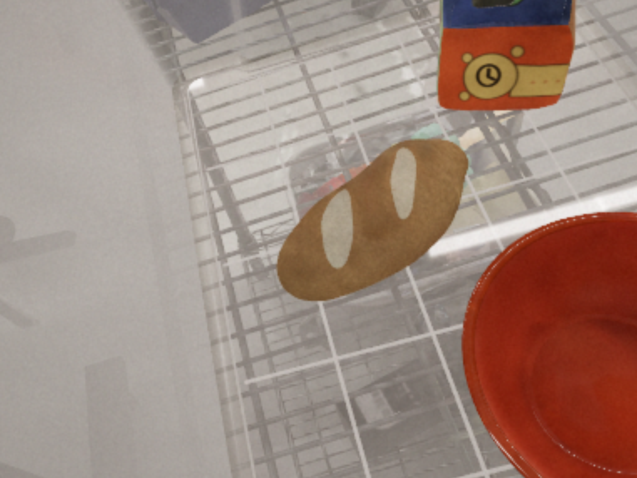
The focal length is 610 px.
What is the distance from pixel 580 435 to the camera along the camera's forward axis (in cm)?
32.8

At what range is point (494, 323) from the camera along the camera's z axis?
335mm

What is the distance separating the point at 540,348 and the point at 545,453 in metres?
0.06

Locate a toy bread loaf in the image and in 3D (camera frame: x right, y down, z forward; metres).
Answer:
(412, 193), at (0.053, -0.027, 0.358)

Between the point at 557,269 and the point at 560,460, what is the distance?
0.329 feet

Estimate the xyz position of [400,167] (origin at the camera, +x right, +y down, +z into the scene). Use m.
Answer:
(0.048, -0.043, 0.366)

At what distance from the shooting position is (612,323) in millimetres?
355

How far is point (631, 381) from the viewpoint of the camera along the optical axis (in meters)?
0.34

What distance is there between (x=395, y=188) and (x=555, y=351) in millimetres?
128

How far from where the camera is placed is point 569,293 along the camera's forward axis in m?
0.36

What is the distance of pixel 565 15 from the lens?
1.235ft

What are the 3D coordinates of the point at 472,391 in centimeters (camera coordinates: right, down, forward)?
(7.2, 7.2, 29.5)

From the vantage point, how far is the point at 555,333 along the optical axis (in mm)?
356

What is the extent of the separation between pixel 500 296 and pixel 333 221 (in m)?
0.10

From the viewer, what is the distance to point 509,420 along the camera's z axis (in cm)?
31.7
